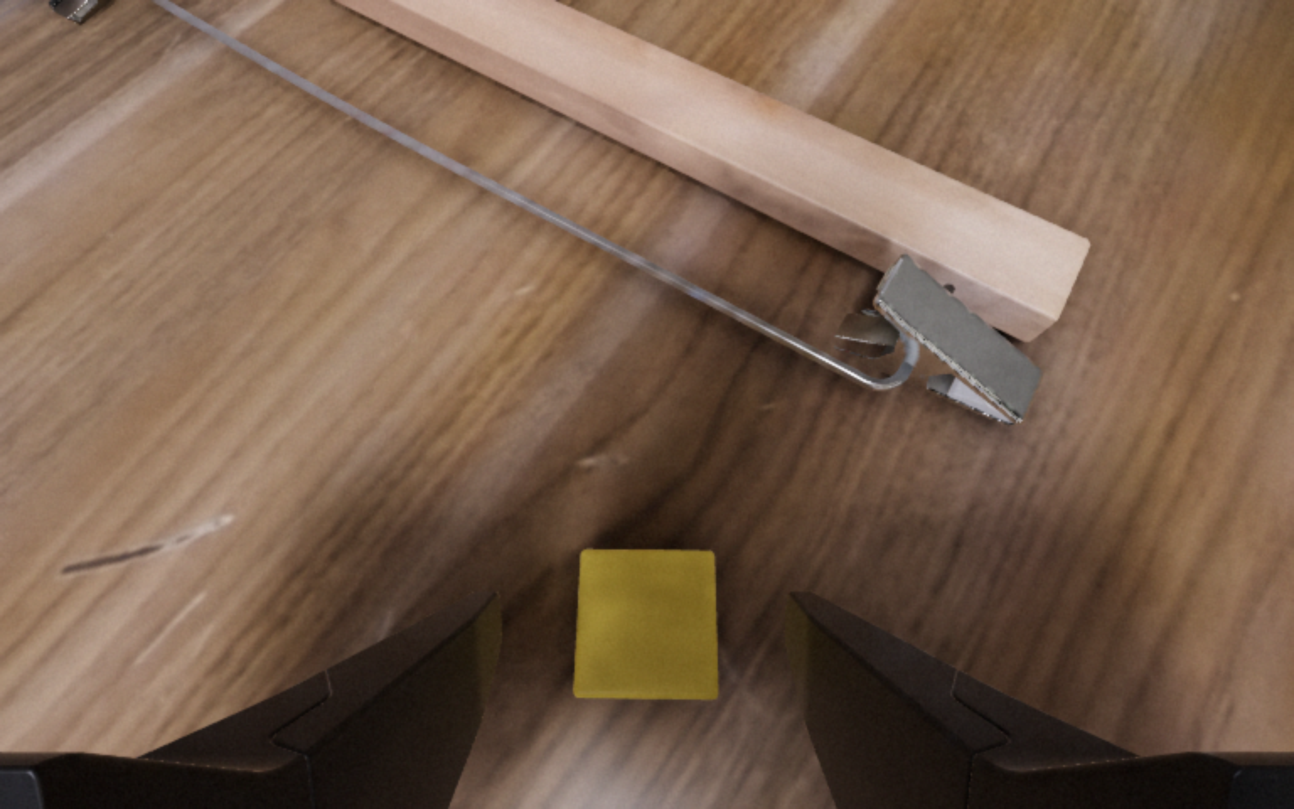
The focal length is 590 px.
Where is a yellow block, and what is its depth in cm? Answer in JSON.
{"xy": [627, 607], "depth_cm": 10.7}
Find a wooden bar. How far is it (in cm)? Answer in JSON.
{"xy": [944, 319], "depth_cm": 13.5}
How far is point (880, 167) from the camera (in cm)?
15.7
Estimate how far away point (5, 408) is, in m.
0.150
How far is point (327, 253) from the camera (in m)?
0.166
